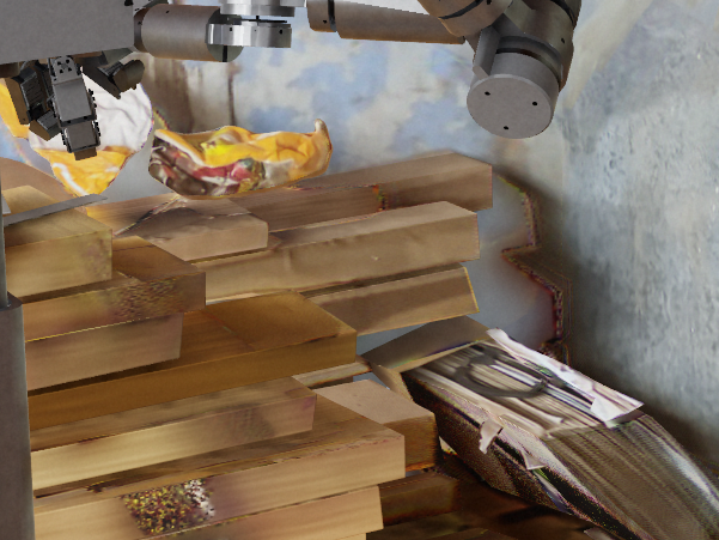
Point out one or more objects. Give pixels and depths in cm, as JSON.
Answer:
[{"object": "crumpled packet", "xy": [203, 156], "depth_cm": 386.7}]

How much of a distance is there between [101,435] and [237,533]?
16.8 cm

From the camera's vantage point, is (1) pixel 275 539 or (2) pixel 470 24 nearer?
(2) pixel 470 24

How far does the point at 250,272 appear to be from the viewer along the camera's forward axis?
393.0 cm

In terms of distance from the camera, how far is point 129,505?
278.6cm

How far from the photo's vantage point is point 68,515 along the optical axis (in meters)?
2.757

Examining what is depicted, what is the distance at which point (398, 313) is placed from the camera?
13.365 ft

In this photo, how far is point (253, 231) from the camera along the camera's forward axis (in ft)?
12.833

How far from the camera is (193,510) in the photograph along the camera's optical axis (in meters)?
2.820

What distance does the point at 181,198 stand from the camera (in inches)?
158.94

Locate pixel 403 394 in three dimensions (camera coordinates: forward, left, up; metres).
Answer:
(4.267, -0.065, -0.183)

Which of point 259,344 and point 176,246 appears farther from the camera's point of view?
point 176,246

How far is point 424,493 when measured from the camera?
3.874 meters

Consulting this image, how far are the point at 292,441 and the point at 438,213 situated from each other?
1242 mm

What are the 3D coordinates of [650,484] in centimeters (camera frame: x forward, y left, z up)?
(398.9, -39.8, -29.3)

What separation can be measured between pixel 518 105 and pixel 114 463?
24.57 inches

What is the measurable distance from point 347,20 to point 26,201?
1.545 feet

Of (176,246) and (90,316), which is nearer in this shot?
(90,316)
